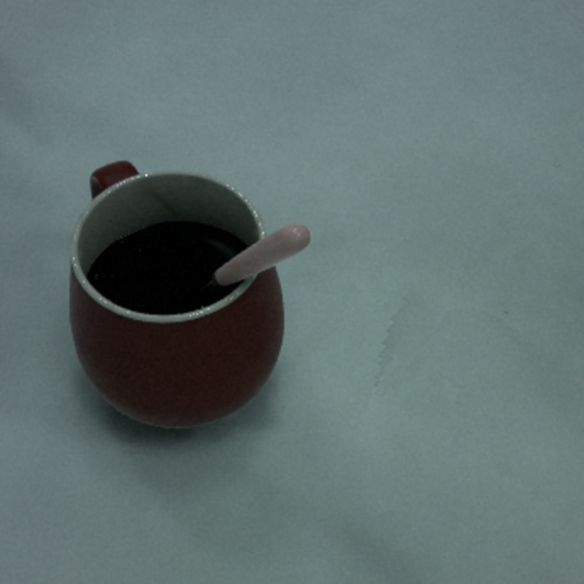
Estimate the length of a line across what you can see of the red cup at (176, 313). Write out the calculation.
True size: about 10.7 cm
Endpoints: (176, 169), (176, 427)
Size in the image = 427 - 169 = 258 px
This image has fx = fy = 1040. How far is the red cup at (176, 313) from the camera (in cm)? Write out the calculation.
Distance from the camera = focal length * true size / size in the image = 1040 * 10.7 / 258 = 43.1 cm
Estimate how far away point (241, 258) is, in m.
0.385
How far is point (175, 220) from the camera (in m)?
0.460
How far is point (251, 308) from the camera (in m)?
0.408
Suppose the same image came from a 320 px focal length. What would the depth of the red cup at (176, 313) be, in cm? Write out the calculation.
Distance from the camera = focal length * true size / size in the image = 320 * 10.7 / 258 = 13.3 cm
